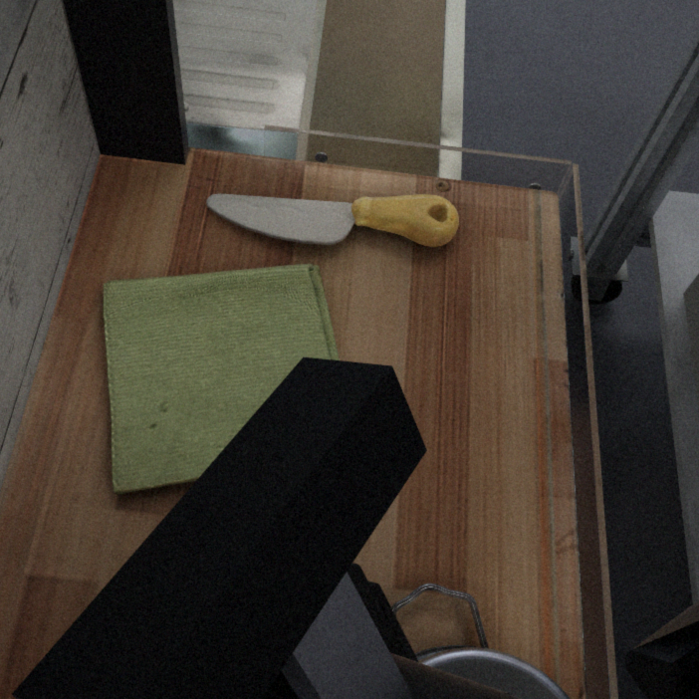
1. Camera-to-toy knife @ (427,223) range? (in cm) Just the number.
43.8
2. Let me know how far beyond pixel (689,551) pixel (609,17) sits along the viewing direction. (in cm) Just the number.
57.9
3. Can you tell how much farther the camera is from pixel (687,132) than from pixel (244,633)? (in cm) Just the number.
64.3
4. Please report the distance between the lens and pixel (653,359). (in cm) Just the number.
103.8
5. Estimate how far from the lens pixel (314,549) is. (in cm) Just the number.
17.1
6. Please compute the straight-line distance between the toy knife @ (427,223) and pixel (689,551). (in cm) Just the number.
45.3
7. Estimate the distance from the camera to pixel (248,527). (in cm) Just the number.
16.2
